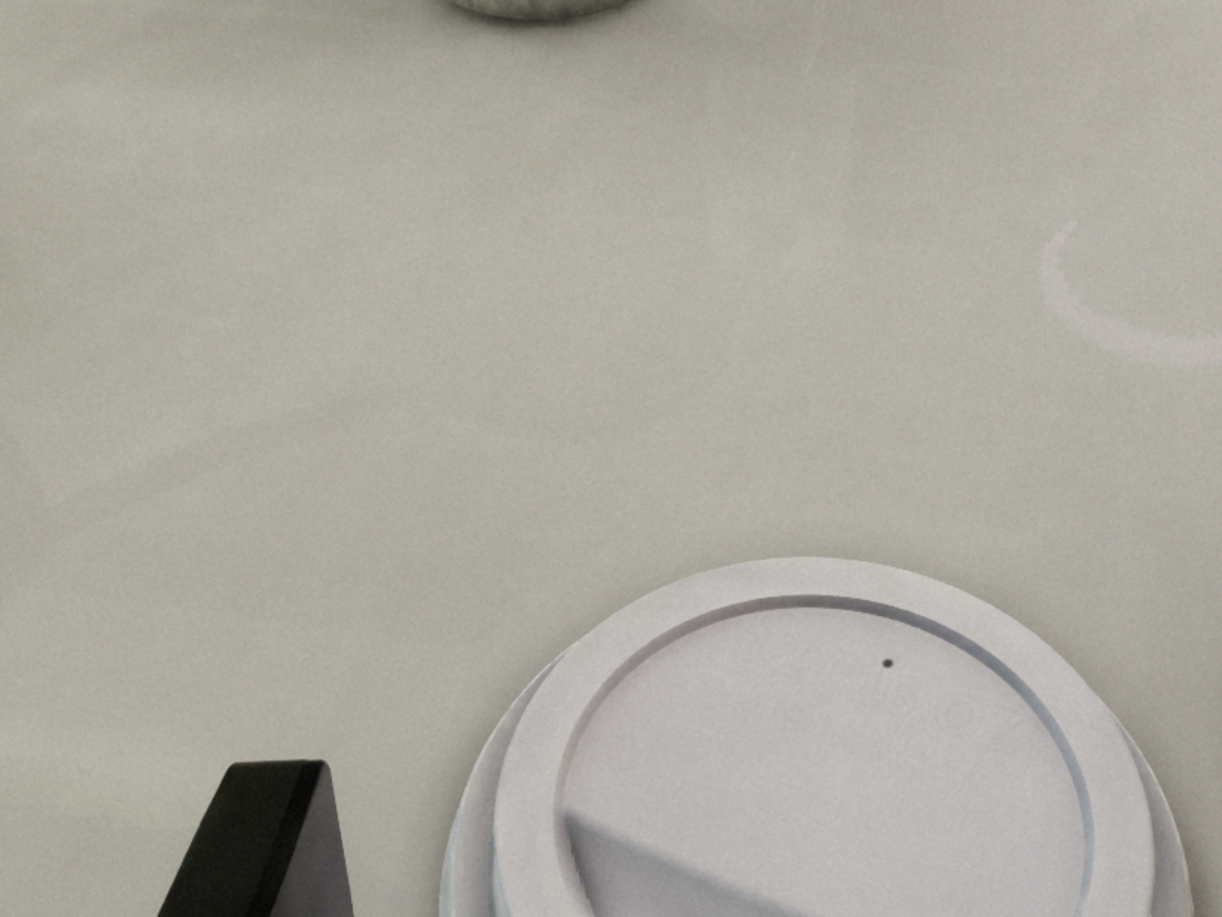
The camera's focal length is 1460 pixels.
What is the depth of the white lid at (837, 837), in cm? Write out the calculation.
Real size ≈ 8.9 cm
Edge pixels: (449, 837), (1179, 837)
Size in the image = 1179 − 449 = 730 px
Depth = focal length × real size ÷ size in the image = 1460 × 8.9 ÷ 730 = 17.8 cm
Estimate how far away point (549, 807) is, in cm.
16.8
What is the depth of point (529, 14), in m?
0.316
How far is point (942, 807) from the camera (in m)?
0.171
